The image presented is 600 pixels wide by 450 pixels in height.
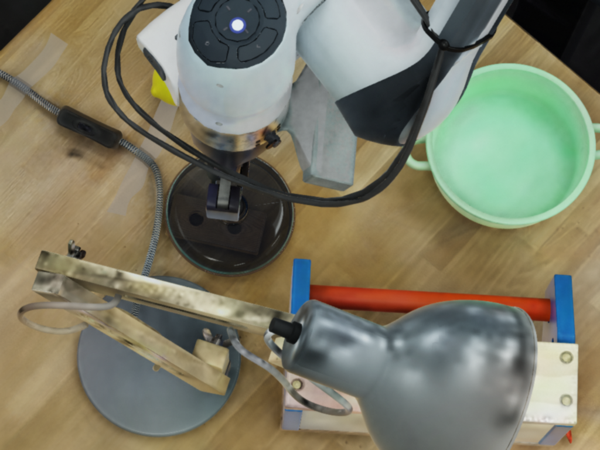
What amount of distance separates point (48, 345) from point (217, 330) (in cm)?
15.5

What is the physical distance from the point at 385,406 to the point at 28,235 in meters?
0.54

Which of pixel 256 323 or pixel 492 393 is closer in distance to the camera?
pixel 492 393

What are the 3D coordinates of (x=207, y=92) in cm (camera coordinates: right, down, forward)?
(-6.7, -9.6, 139.0)

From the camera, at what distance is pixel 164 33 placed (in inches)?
59.22

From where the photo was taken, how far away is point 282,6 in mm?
1353

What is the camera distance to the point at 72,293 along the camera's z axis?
151.3 cm

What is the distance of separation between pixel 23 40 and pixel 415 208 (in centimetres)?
40.7

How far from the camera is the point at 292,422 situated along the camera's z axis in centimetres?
168.9

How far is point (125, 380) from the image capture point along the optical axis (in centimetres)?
173.8

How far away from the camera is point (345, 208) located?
1.80 m

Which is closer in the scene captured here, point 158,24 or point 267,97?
point 267,97

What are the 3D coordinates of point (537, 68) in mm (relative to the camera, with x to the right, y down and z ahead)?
(220, -145, 1781)

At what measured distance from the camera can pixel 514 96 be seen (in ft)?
5.99

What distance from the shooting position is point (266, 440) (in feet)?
5.70

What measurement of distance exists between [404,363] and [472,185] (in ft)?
1.55

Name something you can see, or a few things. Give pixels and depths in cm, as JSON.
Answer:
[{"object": "lamp cable", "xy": [71, 122], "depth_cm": 179.3}, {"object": "grey desk lamp", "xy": [422, 402], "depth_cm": 134.7}, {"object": "light green pot", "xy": [517, 149], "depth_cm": 181.5}]
